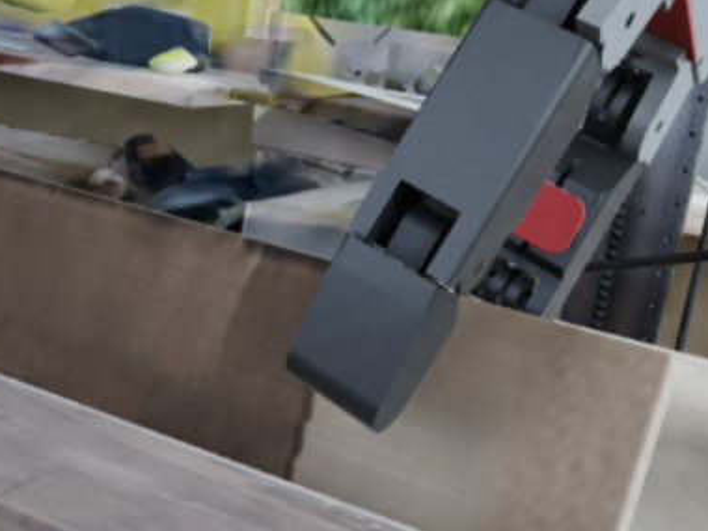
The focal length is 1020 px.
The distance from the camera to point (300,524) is 12 inches.
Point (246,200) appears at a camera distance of 91 inches.
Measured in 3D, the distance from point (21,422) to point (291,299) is 5 inches.
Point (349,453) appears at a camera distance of 15 inches.
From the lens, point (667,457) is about 21 inches away.
